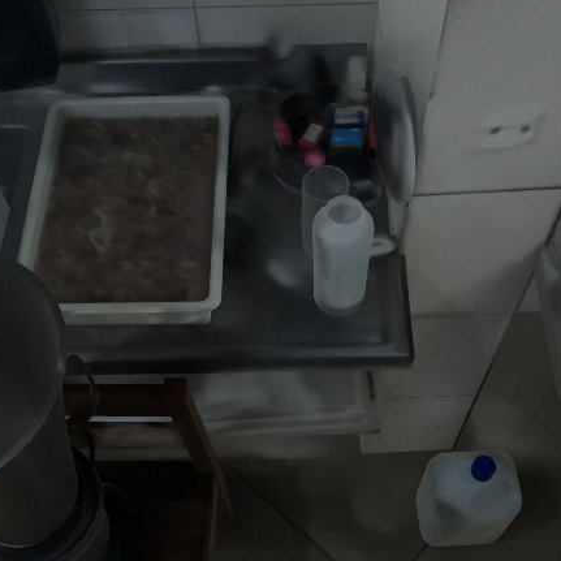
Let me know the depth of the white canister near (492, 492). [centimetres] Tell me briefly. -> About 149 cm from the camera.
What distance is pixel (108, 126) from the camera at? [centimetres] Tell me briefly. -> Estimated at 124 cm.
So how far away from us is pixel (215, 115) in this picture? [centimetres] Answer in a sentence. -> I'd say 124 cm.
How far is pixel (205, 111) from where the picture was taken? [centimetres] Answer in a sentence. -> The depth is 124 cm.
Please report the distance between the lens and pixel (212, 176). [centimetres] Tell me briefly. -> 118 cm, roughly.
In this picture, how far from the camera is pixel (107, 151)? [centimetres] Answer in a sentence. -> That's 121 cm.
Pixel (22, 260) — depth? [centimetres] Answer in a sentence. -> I'd estimate 108 cm.
